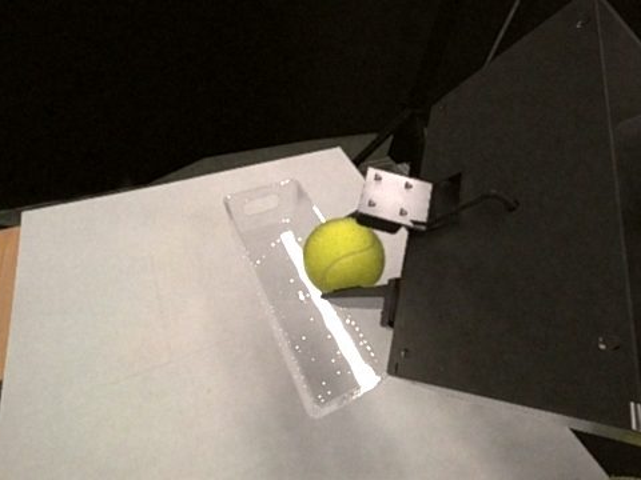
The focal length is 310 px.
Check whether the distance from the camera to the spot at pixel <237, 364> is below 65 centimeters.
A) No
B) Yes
B
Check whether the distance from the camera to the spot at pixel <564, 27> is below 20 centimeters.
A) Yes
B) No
A
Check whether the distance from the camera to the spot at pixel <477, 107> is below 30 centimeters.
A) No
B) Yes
B
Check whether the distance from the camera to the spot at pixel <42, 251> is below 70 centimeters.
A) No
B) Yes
B
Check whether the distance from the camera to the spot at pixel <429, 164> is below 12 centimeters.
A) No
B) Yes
A
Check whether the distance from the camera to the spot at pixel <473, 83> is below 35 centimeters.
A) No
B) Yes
B
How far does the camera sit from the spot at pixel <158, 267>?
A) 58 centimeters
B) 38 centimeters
B
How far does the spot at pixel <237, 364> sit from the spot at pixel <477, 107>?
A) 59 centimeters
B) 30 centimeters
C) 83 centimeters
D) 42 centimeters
B
